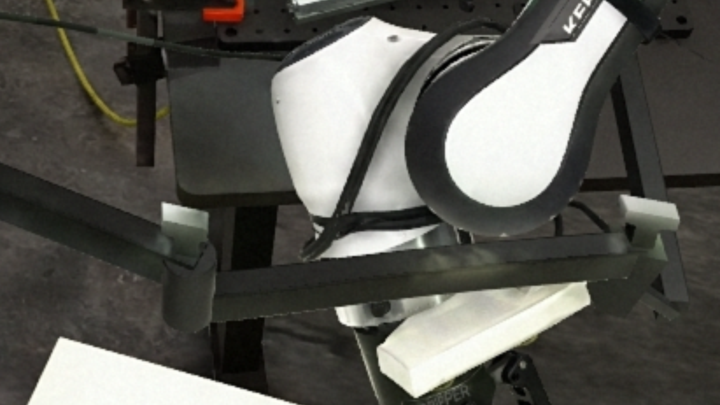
Estimate depth: pixel <204, 120>. Answer: 1.22 m
is pixel <610, 400> further away than 4.5 m from cam Answer: no
how far away is pixel <545, 293> from the camera in this shot Answer: 0.84 m
Compare pixel <438, 221> with pixel <76, 290>: which one is closer to the camera? Answer: pixel <438, 221>
Say how much deeper pixel <605, 370> sits than pixel <338, 188>. Answer: 1.24 m
Distance between pixel <76, 290> and pixel <610, 400> please Answer: 0.80 m
Pixel <438, 221> from pixel <338, 188>, distance? Answer: 0.07 m
